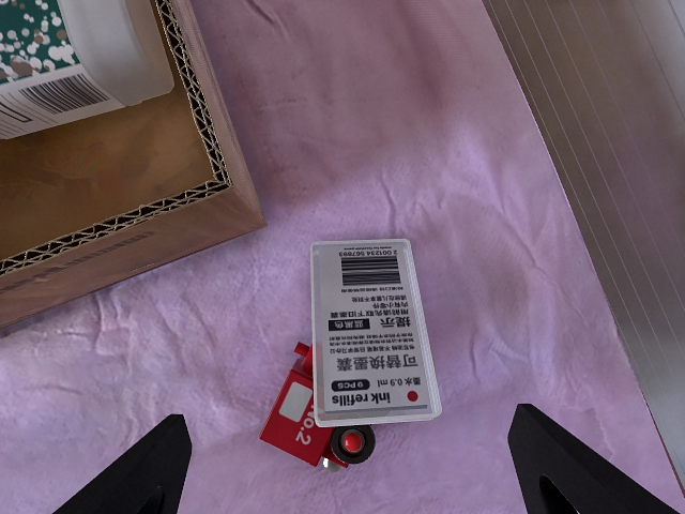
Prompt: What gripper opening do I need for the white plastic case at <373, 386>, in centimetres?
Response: It measures about 5.1 centimetres.

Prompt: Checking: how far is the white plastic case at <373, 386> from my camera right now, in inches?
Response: Looks like 5.9 inches.

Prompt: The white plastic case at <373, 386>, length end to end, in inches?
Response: Probably 3.4 inches.

